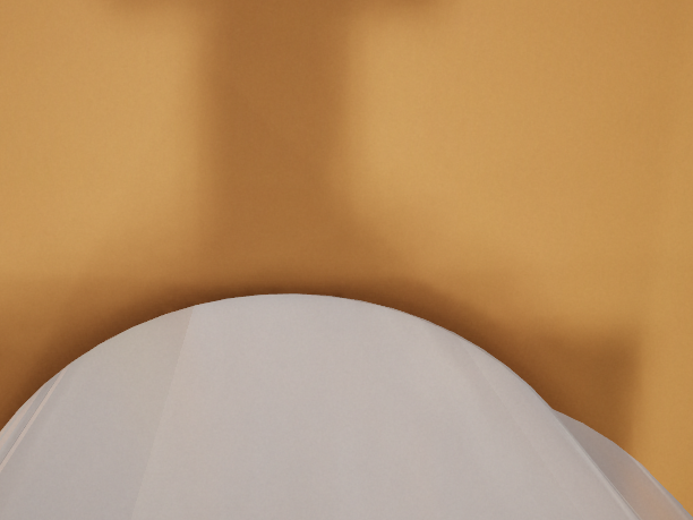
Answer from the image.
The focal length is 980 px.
What's the depth of the tape @ (496,463) in this frame?

Approximately 8.7 centimeters.

What's the depth of the point at (200,143) in this frame?

Approximately 13.4 centimeters.

What's the depth of the point at (668,70) in this frame?

Approximately 13.7 centimeters.

What's the depth of the point at (390,288) in this frame?

Approximately 14.1 centimeters.

What's the depth of the point at (41,62) in this frame?

Approximately 12.9 centimeters.

What's the depth of the point at (227,254) in this frame?

Approximately 13.8 centimeters.

What distance is the point at (675,226) from the camera at?

Approximately 14.2 centimeters.

